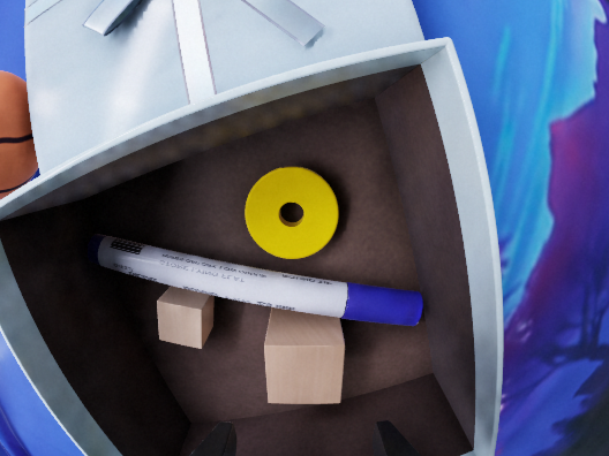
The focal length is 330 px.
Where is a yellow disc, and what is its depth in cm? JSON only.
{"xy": [293, 179], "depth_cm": 12.2}
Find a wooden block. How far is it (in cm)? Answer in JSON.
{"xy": [314, 377], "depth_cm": 11.2}
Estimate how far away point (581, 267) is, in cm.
13.9
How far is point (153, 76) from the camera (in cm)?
9.4
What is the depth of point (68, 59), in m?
0.092
